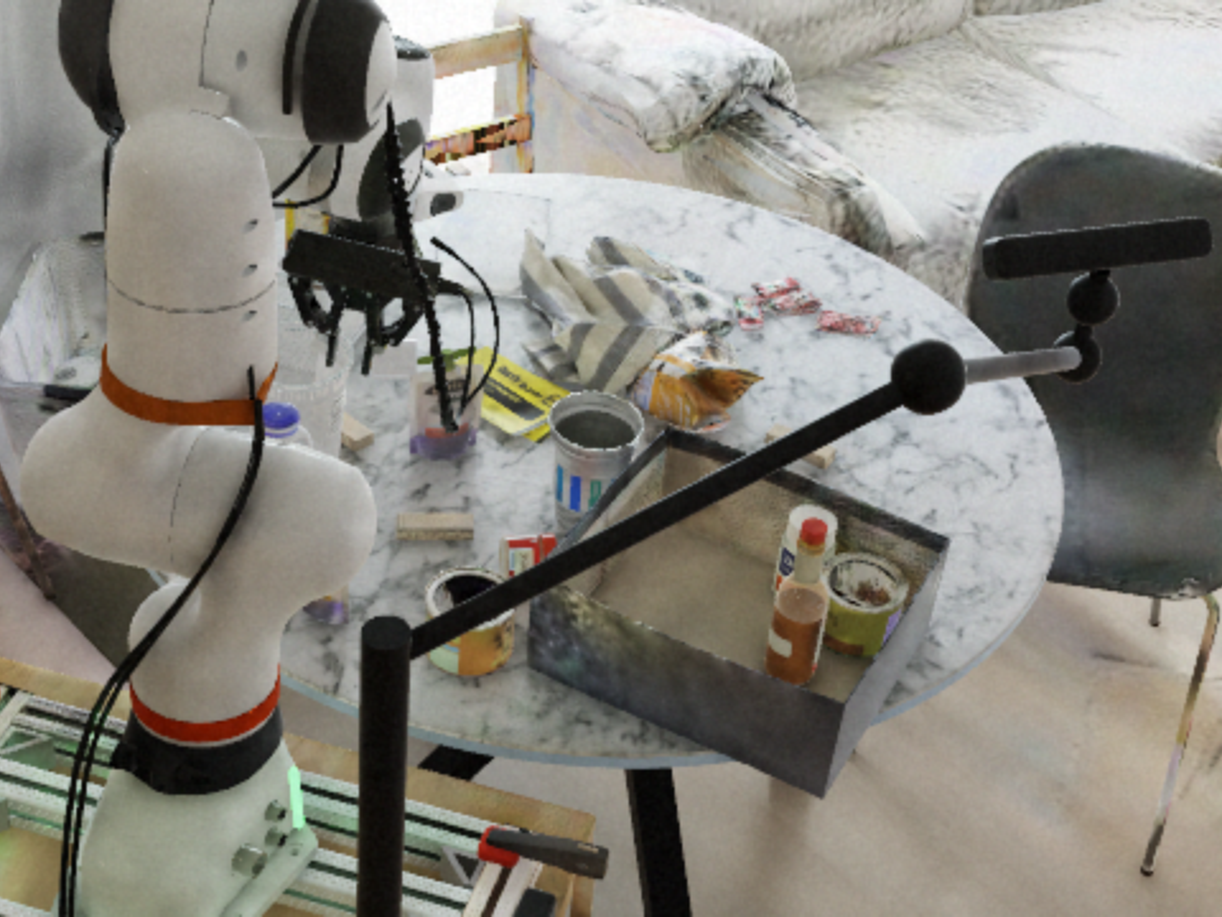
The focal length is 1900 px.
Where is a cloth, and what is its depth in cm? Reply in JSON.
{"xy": [612, 342], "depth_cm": 209.6}
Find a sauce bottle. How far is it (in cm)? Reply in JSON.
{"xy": [793, 640], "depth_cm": 174.8}
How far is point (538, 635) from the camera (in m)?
1.738
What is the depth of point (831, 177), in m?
3.033
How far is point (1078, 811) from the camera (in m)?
2.727
